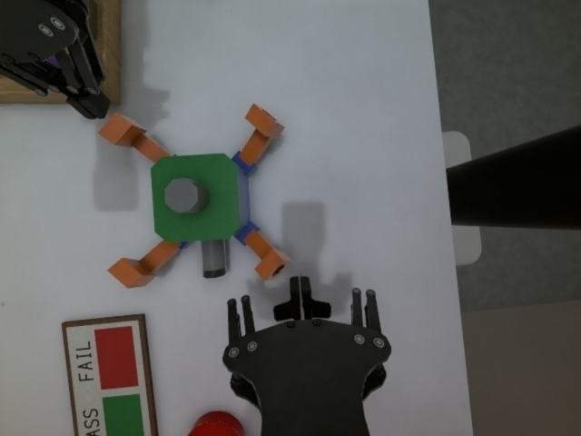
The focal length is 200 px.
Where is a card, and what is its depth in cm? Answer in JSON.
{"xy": [117, 383], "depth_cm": 20.5}
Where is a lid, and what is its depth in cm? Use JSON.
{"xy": [213, 209], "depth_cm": 15.9}
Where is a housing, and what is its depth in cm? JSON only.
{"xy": [263, 122], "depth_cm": 15.4}
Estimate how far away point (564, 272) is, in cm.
94.1
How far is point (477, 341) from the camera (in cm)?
75.0
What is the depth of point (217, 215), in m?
0.159
